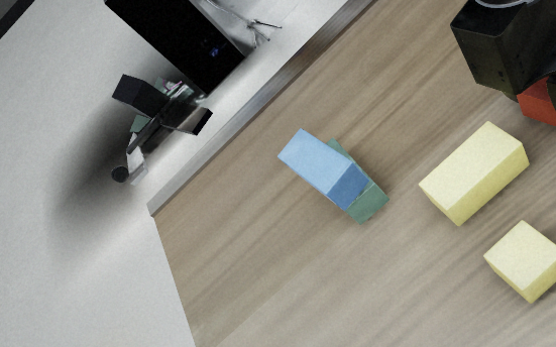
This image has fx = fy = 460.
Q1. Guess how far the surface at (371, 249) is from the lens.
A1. Estimated at 33.0 cm.

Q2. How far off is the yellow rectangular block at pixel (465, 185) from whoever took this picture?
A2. Maybe 28.2 cm.

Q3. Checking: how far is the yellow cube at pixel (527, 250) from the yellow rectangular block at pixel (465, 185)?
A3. roughly 5.4 cm

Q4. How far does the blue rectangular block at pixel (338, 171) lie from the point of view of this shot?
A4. Maybe 30.8 cm.

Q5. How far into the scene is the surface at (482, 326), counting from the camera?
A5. It's 26.6 cm away.

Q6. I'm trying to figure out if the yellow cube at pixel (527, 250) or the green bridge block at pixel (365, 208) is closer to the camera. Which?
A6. The closer one is the yellow cube.

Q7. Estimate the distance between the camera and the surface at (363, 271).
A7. Looks like 32.6 cm.

